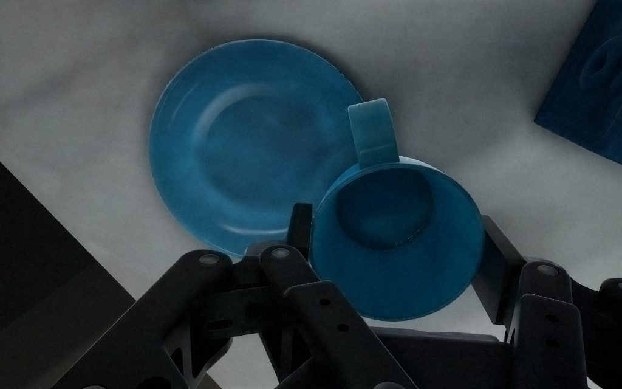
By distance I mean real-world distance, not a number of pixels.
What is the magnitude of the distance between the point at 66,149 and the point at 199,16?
0.284 ft

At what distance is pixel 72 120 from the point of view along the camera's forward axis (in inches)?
7.88

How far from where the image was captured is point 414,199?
7.23 inches

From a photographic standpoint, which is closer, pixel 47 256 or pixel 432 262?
pixel 432 262

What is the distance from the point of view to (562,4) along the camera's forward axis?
0.576 feet

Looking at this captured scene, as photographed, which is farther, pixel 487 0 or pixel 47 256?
pixel 47 256

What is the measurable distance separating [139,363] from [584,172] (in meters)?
0.196

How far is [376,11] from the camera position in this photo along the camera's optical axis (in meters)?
0.179

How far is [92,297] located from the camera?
112.1 cm

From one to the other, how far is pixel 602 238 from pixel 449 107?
97 millimetres

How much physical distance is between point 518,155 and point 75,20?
0.196 meters

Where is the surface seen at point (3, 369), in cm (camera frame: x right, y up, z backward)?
(-82.9, -47.2, -121.5)

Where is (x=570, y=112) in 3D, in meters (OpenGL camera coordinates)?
(0.096, 0.031, -0.168)

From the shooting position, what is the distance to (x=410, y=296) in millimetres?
167

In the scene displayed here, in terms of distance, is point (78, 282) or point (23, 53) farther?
point (78, 282)

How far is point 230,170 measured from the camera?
0.202m

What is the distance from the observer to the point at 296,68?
0.601 feet
